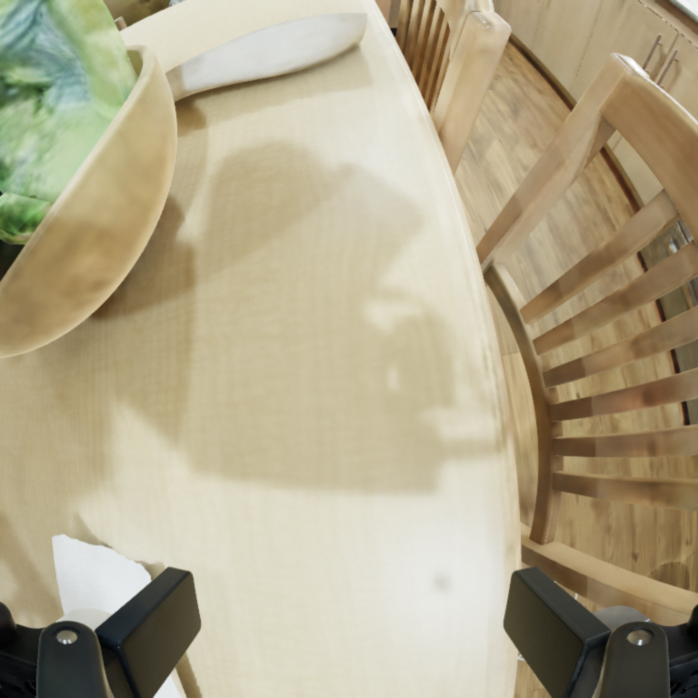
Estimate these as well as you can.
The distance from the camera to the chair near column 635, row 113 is 15.4 centimeters.
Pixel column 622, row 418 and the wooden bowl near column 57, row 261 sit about 129.2 centimeters from each other.
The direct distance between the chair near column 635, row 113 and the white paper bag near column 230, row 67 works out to 37.4 centimeters.
